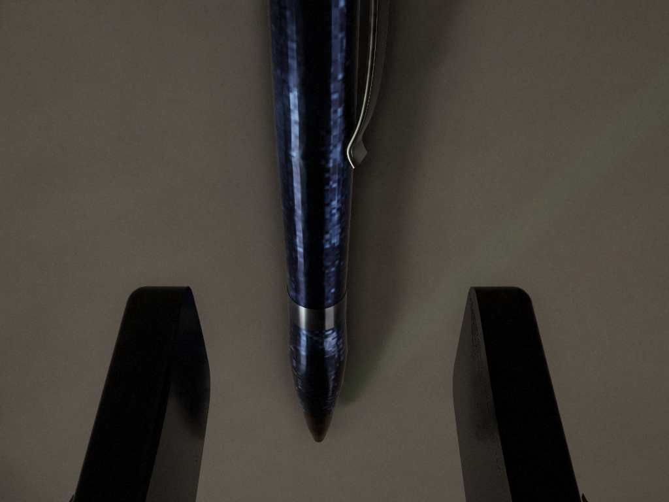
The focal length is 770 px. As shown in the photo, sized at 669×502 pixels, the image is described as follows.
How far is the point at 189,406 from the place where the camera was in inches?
3.51

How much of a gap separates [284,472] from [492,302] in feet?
0.404

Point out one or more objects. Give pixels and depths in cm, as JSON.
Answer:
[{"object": "pen", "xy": [324, 68], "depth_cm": 9.9}]

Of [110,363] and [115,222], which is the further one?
[115,222]

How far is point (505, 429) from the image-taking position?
2.97 inches

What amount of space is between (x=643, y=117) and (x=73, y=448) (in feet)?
0.480

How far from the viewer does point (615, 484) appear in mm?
201

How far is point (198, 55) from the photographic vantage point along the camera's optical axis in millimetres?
110

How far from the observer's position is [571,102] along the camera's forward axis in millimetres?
116

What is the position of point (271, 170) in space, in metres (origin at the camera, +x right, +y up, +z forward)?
(-0.010, 0.013, 0.125)

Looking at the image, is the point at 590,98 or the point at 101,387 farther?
the point at 101,387

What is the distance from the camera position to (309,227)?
0.119m

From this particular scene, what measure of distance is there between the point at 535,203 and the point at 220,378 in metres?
0.077

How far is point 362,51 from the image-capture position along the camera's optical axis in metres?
0.110

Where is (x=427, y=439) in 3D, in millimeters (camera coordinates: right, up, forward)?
(22, -45, 185)

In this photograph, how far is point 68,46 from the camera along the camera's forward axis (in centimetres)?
10.9

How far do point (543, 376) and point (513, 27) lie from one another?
0.170ft
